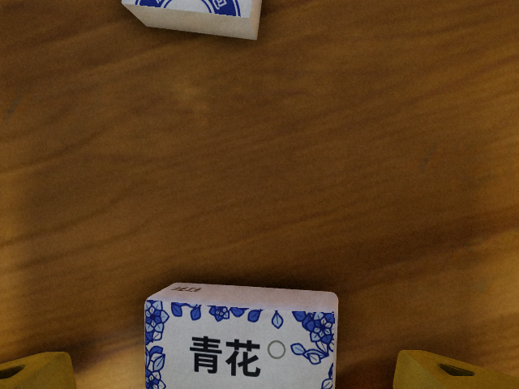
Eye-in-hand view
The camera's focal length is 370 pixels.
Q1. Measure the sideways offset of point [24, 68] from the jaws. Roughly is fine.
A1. 2 in to the left

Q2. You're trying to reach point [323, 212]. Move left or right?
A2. Right

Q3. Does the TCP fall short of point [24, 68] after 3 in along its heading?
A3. No

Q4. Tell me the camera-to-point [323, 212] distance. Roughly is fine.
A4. 4 in

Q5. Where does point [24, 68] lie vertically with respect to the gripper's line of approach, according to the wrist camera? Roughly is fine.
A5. 3 in up

